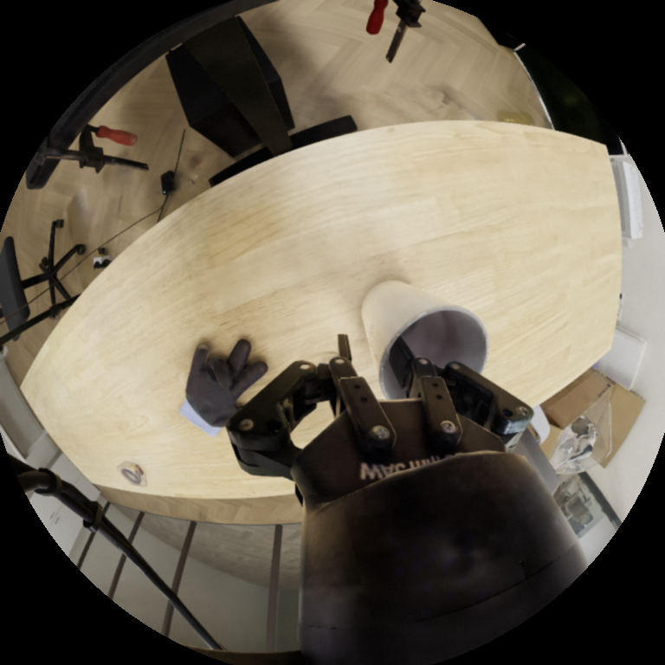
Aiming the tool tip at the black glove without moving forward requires 159 mm to the left and 78 mm down.
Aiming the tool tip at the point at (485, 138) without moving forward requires 164 mm to the right and 227 mm up.
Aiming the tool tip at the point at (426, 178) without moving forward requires 77 mm to the right and 150 mm up.
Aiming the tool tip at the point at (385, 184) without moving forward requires 30 mm to the right and 138 mm up.
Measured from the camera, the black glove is 262 mm away.
